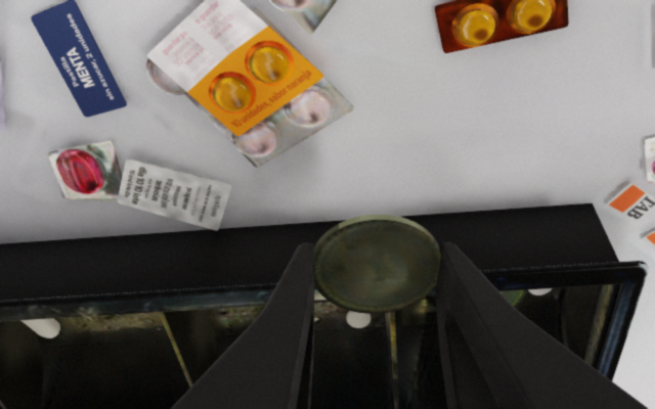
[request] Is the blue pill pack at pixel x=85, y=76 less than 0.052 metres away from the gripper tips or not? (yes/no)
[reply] No
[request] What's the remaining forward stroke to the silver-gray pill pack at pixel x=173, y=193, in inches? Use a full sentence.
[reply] The axial distance from the jaws to the silver-gray pill pack at pixel x=173, y=193 is 2.0 inches.
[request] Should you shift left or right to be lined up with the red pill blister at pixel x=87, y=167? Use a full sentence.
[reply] Relative to the end effector, the red pill blister at pixel x=87, y=167 falls on the left.
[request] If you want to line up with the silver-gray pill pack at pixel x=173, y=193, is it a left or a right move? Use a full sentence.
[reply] The silver-gray pill pack at pixel x=173, y=193 lies to the gripper's left.
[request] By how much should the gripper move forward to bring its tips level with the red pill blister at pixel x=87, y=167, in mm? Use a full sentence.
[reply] The forward offset of the red pill blister at pixel x=87, y=167 from the gripper's fingertips along the approach axis is 47 millimetres.
